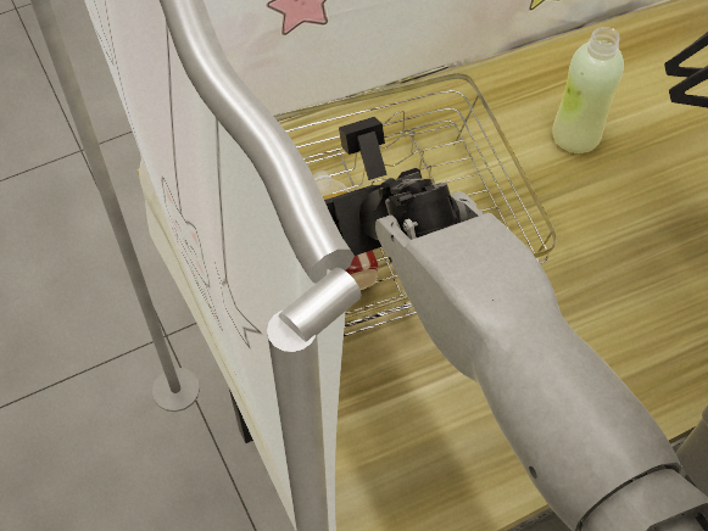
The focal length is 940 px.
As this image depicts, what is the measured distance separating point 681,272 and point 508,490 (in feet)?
1.288

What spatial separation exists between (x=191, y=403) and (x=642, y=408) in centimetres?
135.2

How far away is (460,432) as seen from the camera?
44.50 inches

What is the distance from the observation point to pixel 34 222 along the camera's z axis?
7.247ft

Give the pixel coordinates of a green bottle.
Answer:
(592,95)

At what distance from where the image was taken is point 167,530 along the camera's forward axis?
1808 mm

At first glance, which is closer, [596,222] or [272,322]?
[272,322]

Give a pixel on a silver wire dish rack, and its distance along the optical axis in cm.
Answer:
[407,88], 128.4 cm

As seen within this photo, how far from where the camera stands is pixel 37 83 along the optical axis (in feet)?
8.071

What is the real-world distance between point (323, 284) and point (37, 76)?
7.497 ft

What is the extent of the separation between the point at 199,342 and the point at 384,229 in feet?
4.041

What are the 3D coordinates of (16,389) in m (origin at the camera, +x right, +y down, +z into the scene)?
(-0.719, 0.264, 1.969)

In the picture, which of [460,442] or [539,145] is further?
[539,145]

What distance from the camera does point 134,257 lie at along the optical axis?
1.538 m

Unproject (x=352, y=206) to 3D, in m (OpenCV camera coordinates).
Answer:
(-0.001, -0.063, 1.003)

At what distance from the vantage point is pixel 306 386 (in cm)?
43.7

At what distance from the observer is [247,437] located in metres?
1.885

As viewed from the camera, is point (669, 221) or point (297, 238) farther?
point (669, 221)

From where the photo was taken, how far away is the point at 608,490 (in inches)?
27.03
